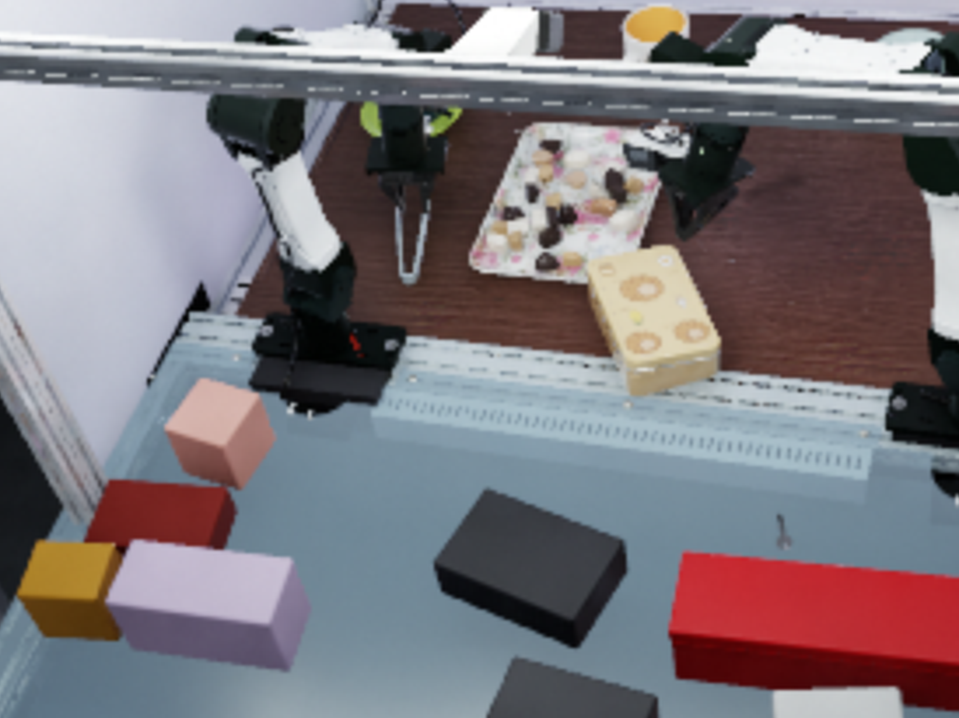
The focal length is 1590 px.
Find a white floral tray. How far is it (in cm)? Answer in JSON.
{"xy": [579, 138], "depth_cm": 225.0}
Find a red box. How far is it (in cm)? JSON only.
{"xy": [733, 632], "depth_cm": 159.5}
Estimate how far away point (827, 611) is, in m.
1.59
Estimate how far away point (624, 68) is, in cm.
118.6
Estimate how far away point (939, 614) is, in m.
1.56
